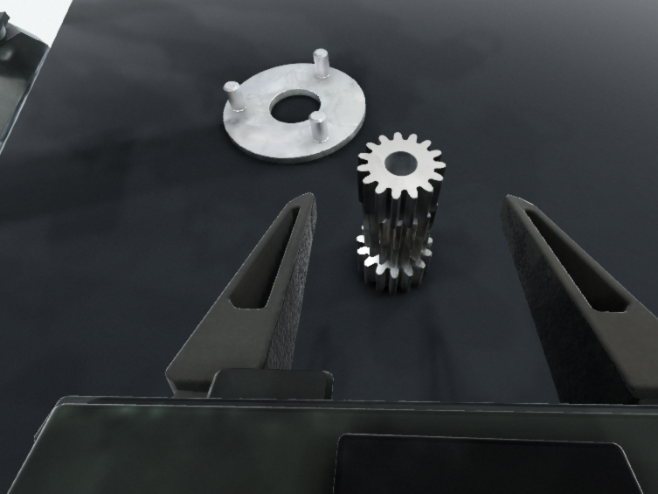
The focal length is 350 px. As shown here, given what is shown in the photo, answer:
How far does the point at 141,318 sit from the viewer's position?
0.849 feet

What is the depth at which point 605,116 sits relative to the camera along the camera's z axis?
297 millimetres

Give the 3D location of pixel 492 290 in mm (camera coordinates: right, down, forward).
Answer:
(114, 29, 235)

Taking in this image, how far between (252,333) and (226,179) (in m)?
0.261

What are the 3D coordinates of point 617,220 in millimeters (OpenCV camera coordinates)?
(224, -21, 247)

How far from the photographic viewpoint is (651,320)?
65mm

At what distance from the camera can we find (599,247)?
239 mm

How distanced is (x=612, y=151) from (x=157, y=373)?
1.287 feet

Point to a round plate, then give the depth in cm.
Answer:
(271, 142), 31.5 cm

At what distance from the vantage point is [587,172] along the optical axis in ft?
0.887

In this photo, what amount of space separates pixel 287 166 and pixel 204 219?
0.265ft

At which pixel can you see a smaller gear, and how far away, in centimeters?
[384,170], 15.8 centimeters

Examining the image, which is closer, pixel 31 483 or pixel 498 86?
pixel 31 483

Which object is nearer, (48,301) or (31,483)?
(31,483)

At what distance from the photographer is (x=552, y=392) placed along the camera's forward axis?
202 mm

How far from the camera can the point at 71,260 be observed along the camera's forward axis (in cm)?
28.9

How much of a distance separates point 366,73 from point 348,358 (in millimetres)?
291

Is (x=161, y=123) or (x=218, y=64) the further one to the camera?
(x=218, y=64)

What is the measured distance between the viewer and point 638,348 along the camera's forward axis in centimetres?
6.0
